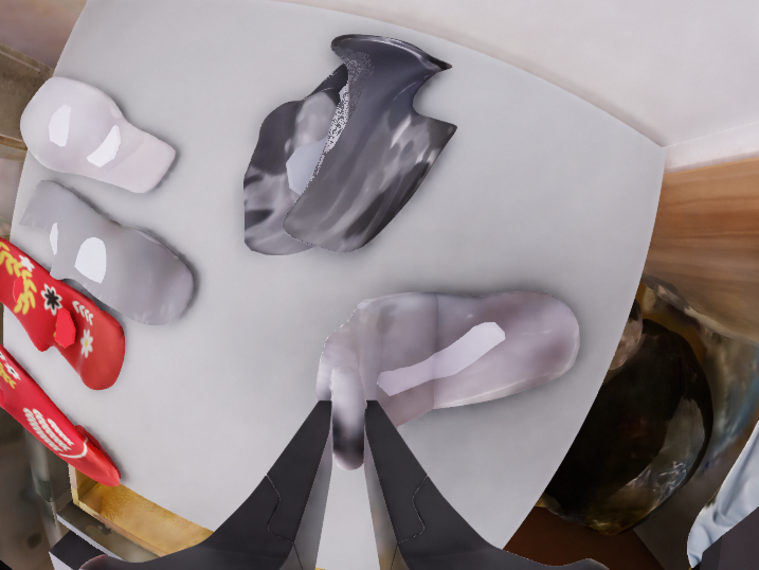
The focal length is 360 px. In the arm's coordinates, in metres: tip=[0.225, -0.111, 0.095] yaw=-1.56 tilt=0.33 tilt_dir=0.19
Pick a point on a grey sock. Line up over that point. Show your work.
Grey sock: pixel (116, 269)
Spot straight below the gripper: (357, 340)
Error right in the image ≈ -0.140 m
Error up in the image ≈ 0.036 m
Image right, in the arm's axes = (cos(yaw), sin(yaw)) = (cos(-1.56), sin(-1.56)) = (0.011, -1.000)
Image up, in the arm's axes = (-sin(yaw), cos(yaw)) = (1.000, 0.011)
Move = error right × image right + error up × image up = -0.140 × (0.011, -1.000) + 0.036 × (1.000, 0.011) = (0.034, 0.140) m
Goal = tip + move = (0.225, -0.111) + (0.034, 0.140) = (0.259, 0.029) m
Length of the move = √(0.034² + 0.140²) = 0.144 m
Lined up before the move (within 0.02 m)? 0.144 ≥ 0.02, so no
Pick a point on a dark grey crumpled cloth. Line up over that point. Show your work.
Dark grey crumpled cloth: pixel (358, 147)
Spot straight below the gripper: (357, 340)
Error right in the image ≈ 0.001 m
Error up in the image ≈ 0.095 m
Image right, in the arm's axes = (cos(yaw), sin(yaw)) = (cos(-1.56), sin(-1.56)) = (0.011, -1.000)
Image up, in the arm's axes = (-sin(yaw), cos(yaw)) = (1.000, 0.011)
Move = error right × image right + error up × image up = 0.001 × (0.011, -1.000) + 0.095 × (1.000, 0.011) = (0.095, 0.000) m
Goal = tip + move = (0.225, -0.111) + (0.095, 0.000) = (0.320, -0.111) m
Length of the move = √(0.095² + 0.000²) = 0.095 m
Lined up before the move (within 0.02 m)? 0.095 ≥ 0.02, so no
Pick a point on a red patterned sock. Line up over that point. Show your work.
Red patterned sock: pixel (77, 338)
Spot straight below the gripper: (357, 340)
Error right in the image ≈ -0.187 m
Error up in the image ≈ -0.012 m
Image right, in the arm's axes = (cos(yaw), sin(yaw)) = (cos(-1.56), sin(-1.56)) = (0.011, -1.000)
Image up, in the arm's axes = (-sin(yaw), cos(yaw)) = (1.000, 0.011)
Move = error right × image right + error up × image up = -0.187 × (0.011, -1.000) + (-0.012) × (1.000, 0.011) = (-0.014, 0.187) m
Goal = tip + move = (0.225, -0.111) + (-0.014, 0.187) = (0.211, 0.076) m
Length of the move = √((-0.014)² + 0.187²) = 0.188 m
Lined up before the move (within 0.02 m)? 0.188 ≥ 0.02, so no
